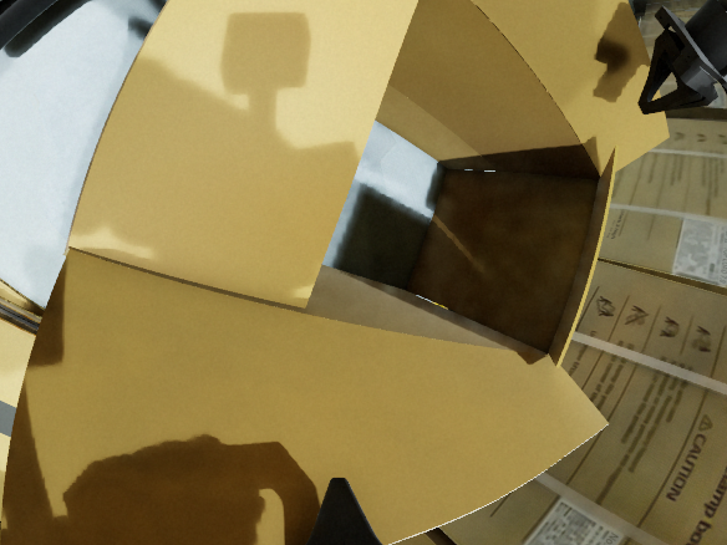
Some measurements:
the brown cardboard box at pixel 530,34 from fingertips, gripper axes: right by 6.9 in; up by 8.9 in; forward by 7.5 in
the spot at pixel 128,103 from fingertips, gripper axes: left by 3.7 in; up by 5.1 in; forward by 2.8 in
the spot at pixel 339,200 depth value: 7.9 in
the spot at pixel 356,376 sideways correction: right by 0.5 in
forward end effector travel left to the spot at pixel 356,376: 3.1 in
